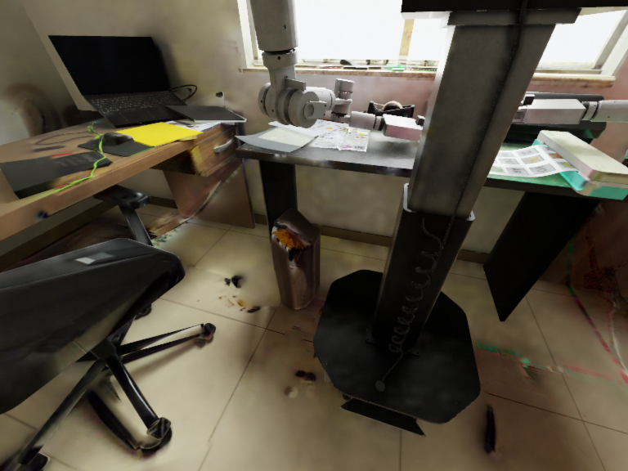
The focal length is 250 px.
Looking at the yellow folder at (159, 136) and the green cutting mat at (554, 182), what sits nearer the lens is the green cutting mat.
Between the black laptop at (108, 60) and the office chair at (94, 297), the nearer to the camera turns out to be the office chair.
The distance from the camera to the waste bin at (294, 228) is 1091 mm.
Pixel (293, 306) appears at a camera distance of 1254 mm.
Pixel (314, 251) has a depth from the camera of 1132 mm.
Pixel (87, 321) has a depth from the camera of 626 mm.
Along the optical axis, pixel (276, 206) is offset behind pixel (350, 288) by 268 mm.
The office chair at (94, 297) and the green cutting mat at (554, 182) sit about 1306 mm from each other.
